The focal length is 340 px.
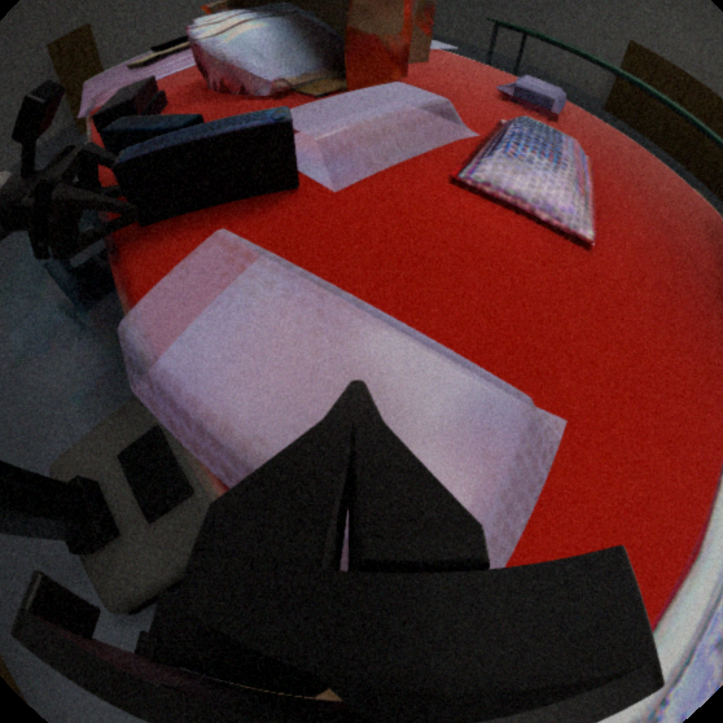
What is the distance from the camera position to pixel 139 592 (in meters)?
0.538

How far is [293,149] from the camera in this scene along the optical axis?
0.232m

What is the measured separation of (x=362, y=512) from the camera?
4.8 cm

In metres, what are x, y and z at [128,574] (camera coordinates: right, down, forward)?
(-0.543, 0.505, 0.550)

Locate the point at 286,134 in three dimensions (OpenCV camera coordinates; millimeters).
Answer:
(-59, -176, 217)

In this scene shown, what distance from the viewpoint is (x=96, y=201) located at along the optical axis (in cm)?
18.6

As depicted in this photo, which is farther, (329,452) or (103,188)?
(103,188)

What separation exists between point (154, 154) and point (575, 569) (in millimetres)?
314

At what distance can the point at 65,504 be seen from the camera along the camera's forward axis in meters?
0.475

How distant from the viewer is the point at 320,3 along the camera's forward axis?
40.4 centimetres

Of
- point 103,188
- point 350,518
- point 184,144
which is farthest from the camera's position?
point 103,188

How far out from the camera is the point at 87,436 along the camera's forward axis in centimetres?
69.4

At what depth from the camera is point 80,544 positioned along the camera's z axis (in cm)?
49.7

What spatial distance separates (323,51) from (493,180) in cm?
43.7

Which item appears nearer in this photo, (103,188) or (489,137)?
(103,188)

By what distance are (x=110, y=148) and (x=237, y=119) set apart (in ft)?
0.654

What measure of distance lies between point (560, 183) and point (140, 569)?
39.65 inches
